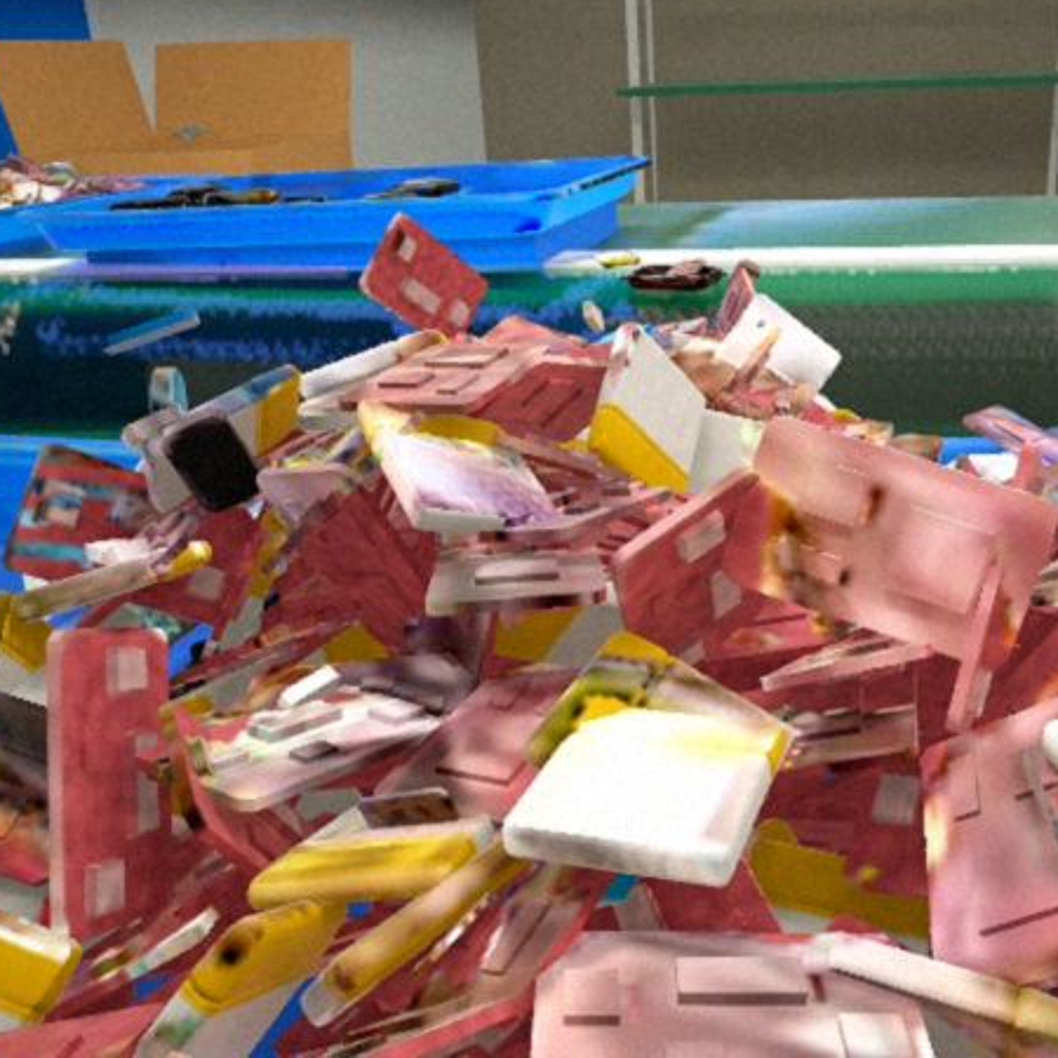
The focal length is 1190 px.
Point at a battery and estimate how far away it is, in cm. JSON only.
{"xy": [697, 800], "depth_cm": 9.4}
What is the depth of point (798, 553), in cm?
11.3
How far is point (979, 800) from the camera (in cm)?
10.4
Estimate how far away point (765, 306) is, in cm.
20.3
